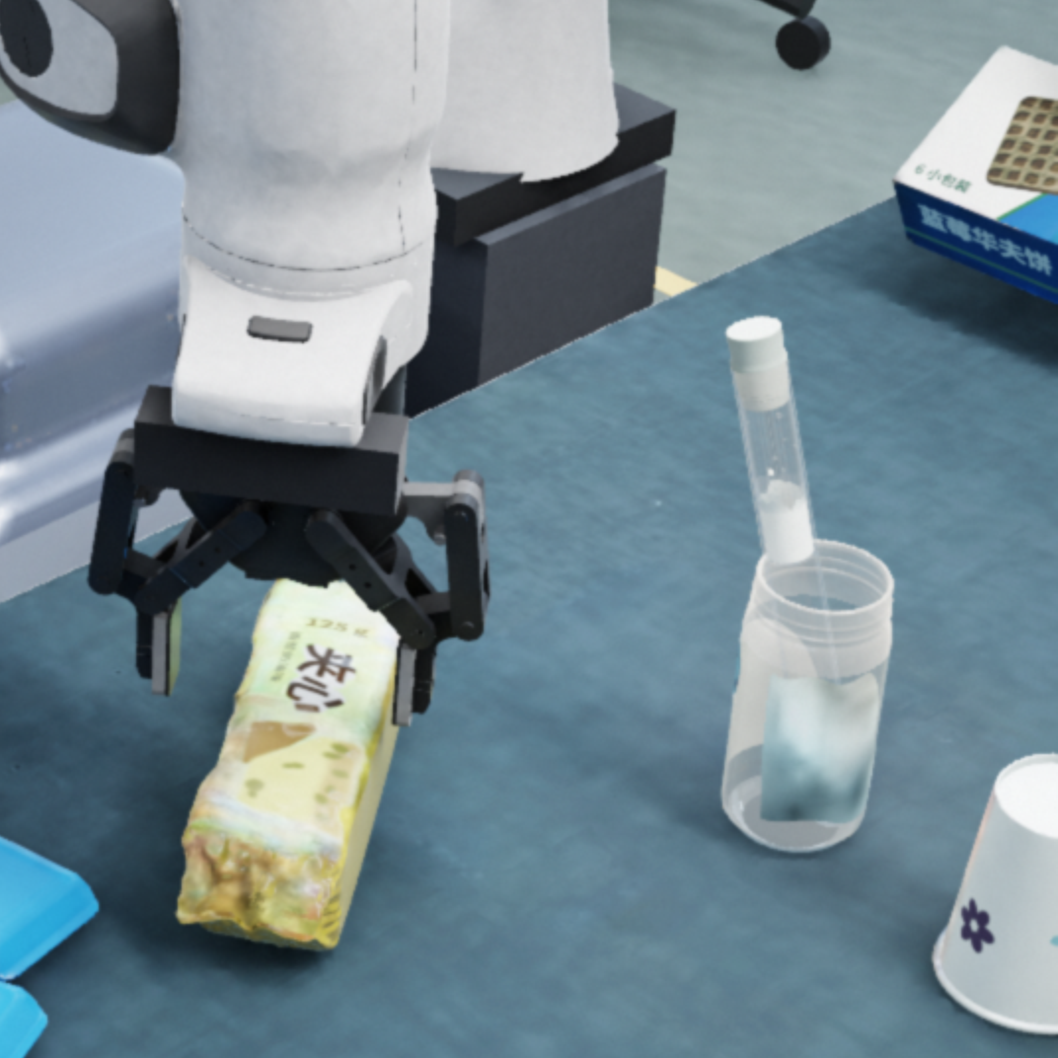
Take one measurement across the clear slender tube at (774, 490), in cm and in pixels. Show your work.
Actual size ~ 2.1 cm
Opposite edges: (752, 495), (807, 485)
Apparent size = sqrt((807 - 752)**2 + (495 - 485)**2) = 56 px
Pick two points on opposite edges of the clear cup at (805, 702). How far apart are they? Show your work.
Actual size ~ 12.1 cm
Opposite edges: (784, 850), (830, 540)
Apparent size = sqrt((830 - 784)**2 + (850 - 540)**2) = 313 px
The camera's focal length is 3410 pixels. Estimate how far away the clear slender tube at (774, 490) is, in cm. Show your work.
Distance from the camera = focal length * actual size / apparent size = 3410 * 2.1 / 56 = 127.9 cm
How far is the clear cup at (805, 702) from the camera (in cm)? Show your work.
Distance from the camera = focal length * actual size / apparent size = 3410 * 12.1 / 313 = 131.8 cm
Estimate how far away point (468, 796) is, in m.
1.351
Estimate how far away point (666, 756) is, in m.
1.380
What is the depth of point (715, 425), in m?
1.607
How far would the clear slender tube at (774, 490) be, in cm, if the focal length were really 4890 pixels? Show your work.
Distance from the camera = focal length * actual size / apparent size = 4890 * 2.1 / 56 = 183.4 cm
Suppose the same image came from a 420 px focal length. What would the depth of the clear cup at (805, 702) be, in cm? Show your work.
Distance from the camera = focal length * actual size / apparent size = 420 * 12.1 / 313 = 16.2 cm
